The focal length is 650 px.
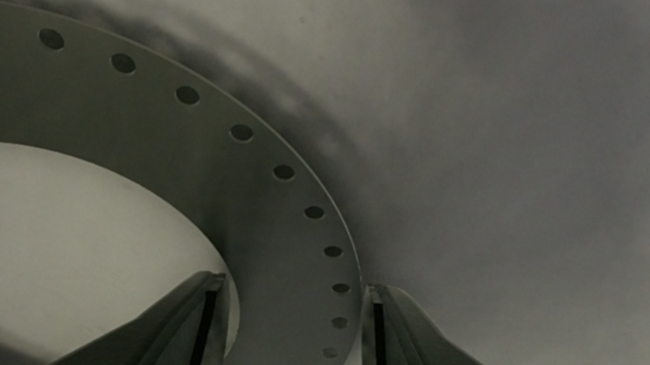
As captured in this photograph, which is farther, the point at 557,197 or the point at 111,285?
the point at 111,285

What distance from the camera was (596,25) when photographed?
0.113m

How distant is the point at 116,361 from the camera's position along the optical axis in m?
0.093

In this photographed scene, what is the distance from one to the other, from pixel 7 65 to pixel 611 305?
14.1cm

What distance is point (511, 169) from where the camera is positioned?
0.438 ft

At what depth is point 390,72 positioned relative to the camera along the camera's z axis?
0.121m

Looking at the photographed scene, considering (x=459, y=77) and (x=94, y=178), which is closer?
(x=459, y=77)

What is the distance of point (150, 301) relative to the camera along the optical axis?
16.8 cm

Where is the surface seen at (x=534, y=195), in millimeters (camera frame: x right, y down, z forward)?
(45, 3, 137)

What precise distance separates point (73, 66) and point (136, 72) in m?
0.010

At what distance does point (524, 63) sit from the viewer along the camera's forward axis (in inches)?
4.65

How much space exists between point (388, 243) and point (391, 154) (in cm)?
2.5

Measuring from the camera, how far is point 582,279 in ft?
0.500

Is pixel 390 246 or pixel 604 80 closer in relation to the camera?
pixel 604 80

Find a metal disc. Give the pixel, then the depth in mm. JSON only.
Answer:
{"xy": [241, 179], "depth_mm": 125}

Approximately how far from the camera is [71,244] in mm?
157

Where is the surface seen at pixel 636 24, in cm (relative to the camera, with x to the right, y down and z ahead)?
(5.5, -2.8, 11.2)

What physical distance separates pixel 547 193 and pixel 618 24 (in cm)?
3.9
